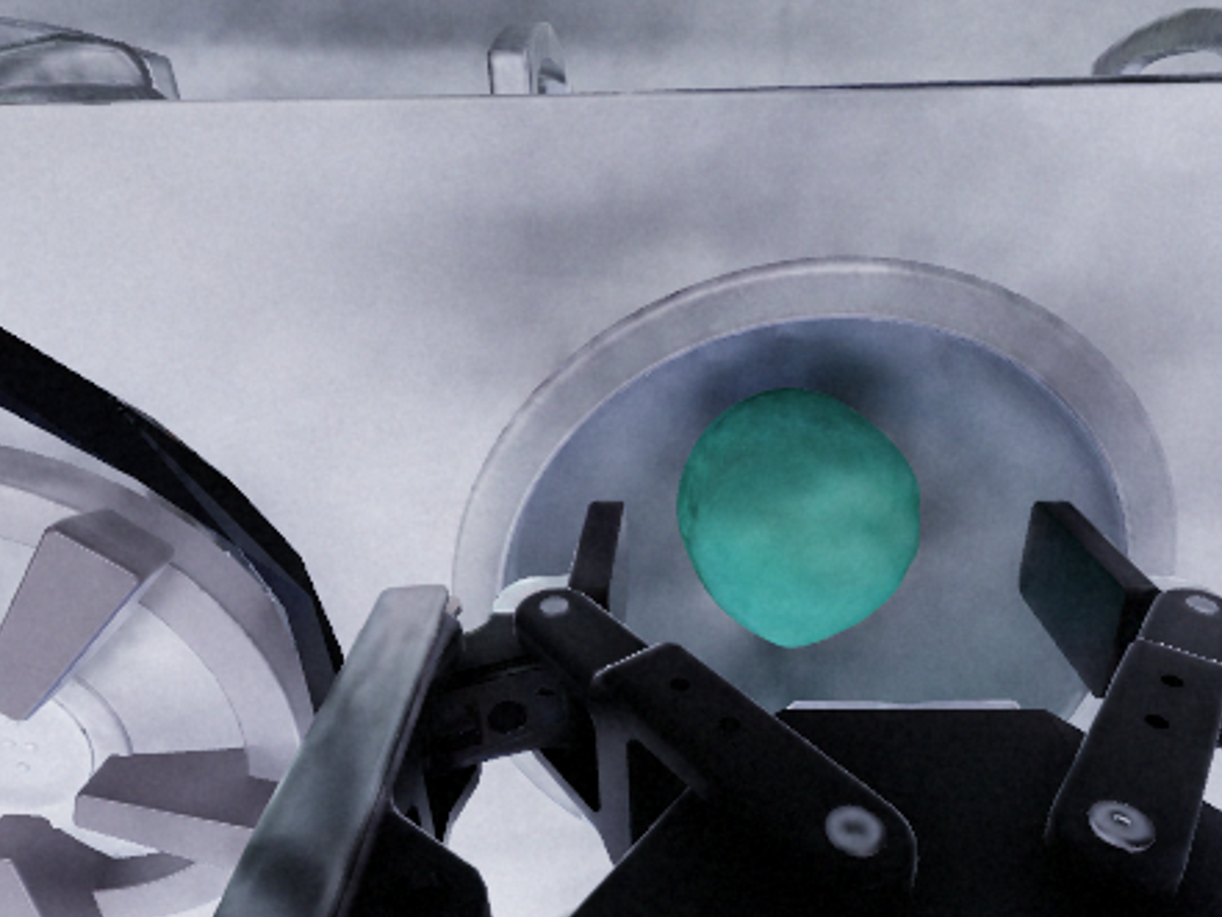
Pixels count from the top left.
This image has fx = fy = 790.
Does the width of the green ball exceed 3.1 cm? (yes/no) yes
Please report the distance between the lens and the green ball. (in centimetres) 17.5 cm
